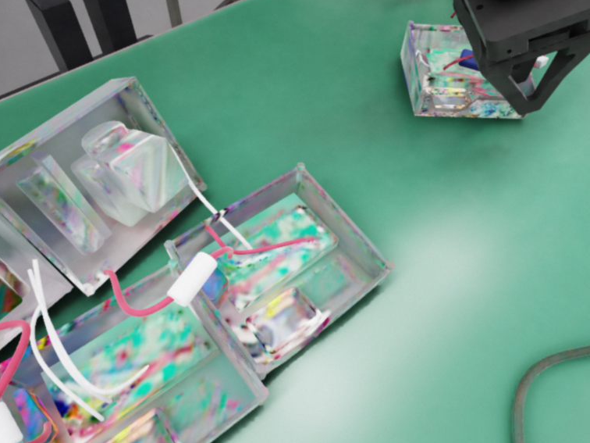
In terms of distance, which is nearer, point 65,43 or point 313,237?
point 313,237

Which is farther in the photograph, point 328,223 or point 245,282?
point 328,223

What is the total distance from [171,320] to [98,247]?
0.058 metres

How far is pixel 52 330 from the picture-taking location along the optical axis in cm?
19.2

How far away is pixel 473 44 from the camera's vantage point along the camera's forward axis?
0.255m

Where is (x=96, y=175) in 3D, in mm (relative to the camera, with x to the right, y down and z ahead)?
(-100, -23, 216)

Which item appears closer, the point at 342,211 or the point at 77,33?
the point at 342,211

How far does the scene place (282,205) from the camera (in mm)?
264

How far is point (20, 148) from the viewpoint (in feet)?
0.659

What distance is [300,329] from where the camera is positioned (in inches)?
9.04

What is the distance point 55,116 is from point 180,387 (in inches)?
5.95

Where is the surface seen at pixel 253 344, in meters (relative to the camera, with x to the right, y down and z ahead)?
(-0.022, 0.065, 0.228)

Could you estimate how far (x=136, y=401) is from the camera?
200 millimetres

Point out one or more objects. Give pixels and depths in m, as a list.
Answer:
- dark cord (517, 399): 0.218 m

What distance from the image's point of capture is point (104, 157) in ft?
0.697

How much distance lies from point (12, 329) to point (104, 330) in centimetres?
4.6

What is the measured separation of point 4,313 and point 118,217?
7.4cm

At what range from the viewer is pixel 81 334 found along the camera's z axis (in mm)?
206
